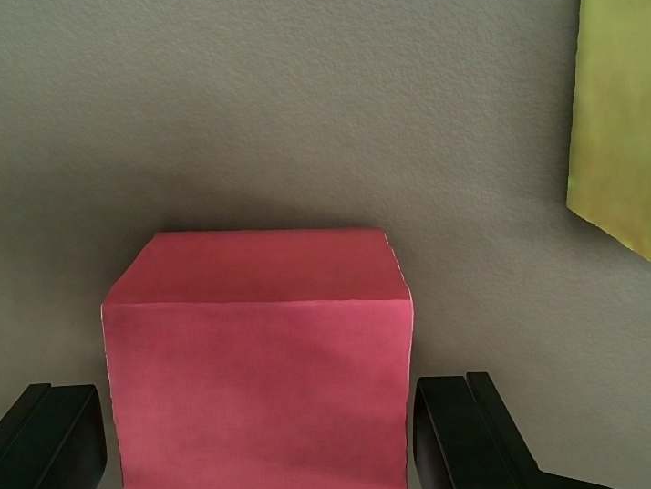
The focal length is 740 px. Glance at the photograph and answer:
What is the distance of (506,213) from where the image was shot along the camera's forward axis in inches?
7.79

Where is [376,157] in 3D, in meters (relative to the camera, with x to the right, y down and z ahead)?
(0.013, -0.023, 0.193)

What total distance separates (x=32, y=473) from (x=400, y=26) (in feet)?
0.425

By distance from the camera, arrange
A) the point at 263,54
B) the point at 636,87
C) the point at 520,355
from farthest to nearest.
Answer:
the point at 520,355 > the point at 263,54 > the point at 636,87

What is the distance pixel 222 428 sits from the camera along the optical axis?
0.146 metres

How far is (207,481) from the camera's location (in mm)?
149

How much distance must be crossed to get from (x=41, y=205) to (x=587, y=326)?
0.496ft

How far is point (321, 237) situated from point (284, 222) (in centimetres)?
1.5

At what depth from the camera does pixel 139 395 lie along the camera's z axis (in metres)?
0.144

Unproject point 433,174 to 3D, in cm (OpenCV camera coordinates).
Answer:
(2.8, -1.8, 19.4)

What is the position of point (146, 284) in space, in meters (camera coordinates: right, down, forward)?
(-0.036, 0.008, 0.149)

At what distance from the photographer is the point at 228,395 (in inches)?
5.68

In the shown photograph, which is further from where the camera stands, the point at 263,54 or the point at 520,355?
the point at 520,355

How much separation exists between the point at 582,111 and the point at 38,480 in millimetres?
146

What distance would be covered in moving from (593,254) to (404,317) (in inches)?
3.34

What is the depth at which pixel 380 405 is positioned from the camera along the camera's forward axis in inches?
5.73

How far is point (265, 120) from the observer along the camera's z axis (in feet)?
0.621

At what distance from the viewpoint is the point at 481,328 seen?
20.6 cm

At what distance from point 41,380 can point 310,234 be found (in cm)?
8.7

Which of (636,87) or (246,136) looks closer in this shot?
(636,87)

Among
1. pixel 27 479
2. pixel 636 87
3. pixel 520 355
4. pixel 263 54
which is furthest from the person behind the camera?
pixel 520 355

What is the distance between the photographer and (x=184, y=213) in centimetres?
19.5
